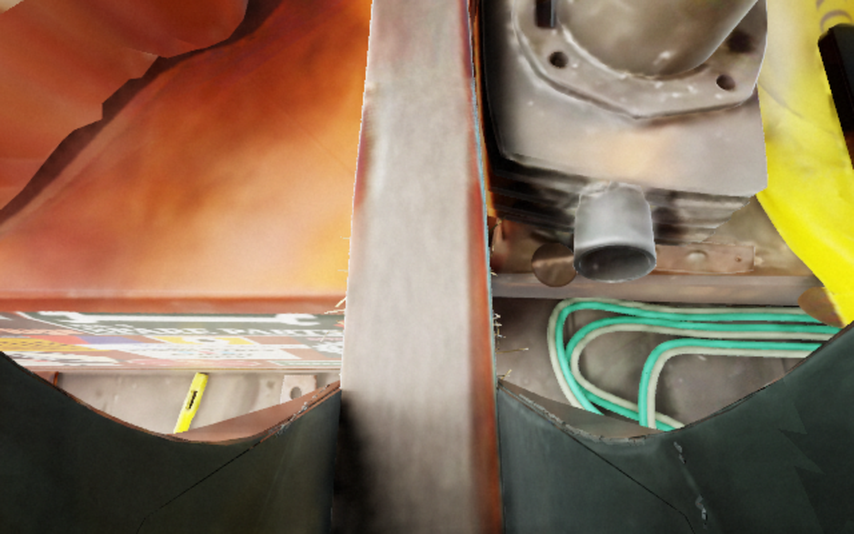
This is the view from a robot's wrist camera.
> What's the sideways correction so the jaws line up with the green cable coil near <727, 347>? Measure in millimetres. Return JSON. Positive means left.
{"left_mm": -263}
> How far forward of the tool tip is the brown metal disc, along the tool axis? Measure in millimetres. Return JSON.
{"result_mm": 124}
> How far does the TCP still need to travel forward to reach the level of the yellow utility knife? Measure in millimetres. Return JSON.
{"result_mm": 126}
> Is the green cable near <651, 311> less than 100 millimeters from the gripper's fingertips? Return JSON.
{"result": false}
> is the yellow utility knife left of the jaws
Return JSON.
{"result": true}
